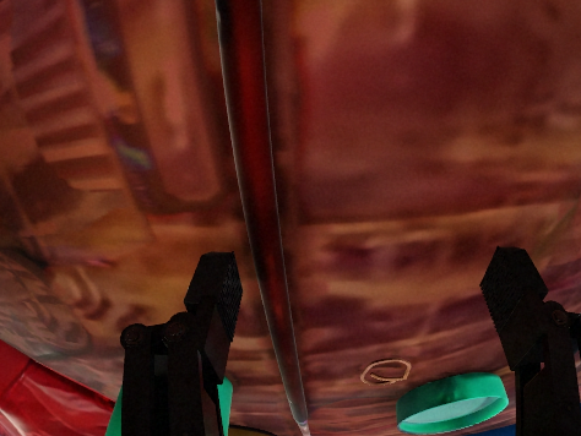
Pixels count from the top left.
Compared with the fingertips, the rubber band located at [392, 359] sits off to the side by 1.7cm to the right.
Along the gripper's pointing direction, the rubber band located at [392, 359] lies ahead of the fingertips by 0.6cm.
